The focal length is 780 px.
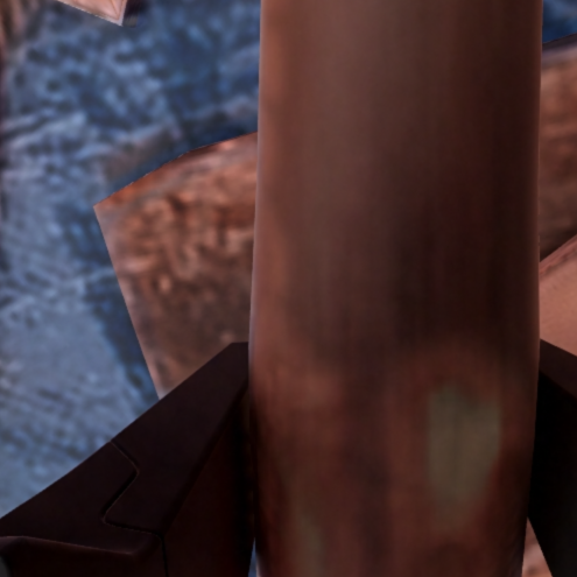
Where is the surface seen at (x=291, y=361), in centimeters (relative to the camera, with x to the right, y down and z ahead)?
(0.0, 0.7, 7.8)

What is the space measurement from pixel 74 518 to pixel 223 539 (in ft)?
0.071

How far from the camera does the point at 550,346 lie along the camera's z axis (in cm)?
10.1

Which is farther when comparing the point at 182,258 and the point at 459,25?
the point at 182,258

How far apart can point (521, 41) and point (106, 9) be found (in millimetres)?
121

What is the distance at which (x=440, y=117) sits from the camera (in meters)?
0.068

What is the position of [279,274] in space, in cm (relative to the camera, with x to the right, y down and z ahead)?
(-0.1, -0.1, 7.8)

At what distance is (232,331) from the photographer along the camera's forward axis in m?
0.175

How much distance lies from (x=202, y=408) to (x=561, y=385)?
0.040 meters

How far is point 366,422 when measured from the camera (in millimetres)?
76

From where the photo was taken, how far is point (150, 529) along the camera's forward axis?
2.44 inches

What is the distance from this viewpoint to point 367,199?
70 mm

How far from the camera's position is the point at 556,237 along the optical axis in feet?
0.515

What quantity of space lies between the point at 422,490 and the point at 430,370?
13 mm

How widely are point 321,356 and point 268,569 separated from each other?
30 millimetres

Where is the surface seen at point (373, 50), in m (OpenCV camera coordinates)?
(0.007, -0.021, 0.067)

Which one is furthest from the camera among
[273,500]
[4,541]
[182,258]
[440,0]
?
[182,258]

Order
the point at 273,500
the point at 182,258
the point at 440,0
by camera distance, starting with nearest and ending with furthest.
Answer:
the point at 440,0, the point at 273,500, the point at 182,258

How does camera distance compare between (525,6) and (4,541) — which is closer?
(4,541)

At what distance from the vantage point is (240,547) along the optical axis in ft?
0.298

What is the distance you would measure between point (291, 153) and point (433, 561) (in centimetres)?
4.4

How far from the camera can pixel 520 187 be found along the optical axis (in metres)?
0.073

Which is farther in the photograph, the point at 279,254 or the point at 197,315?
the point at 197,315
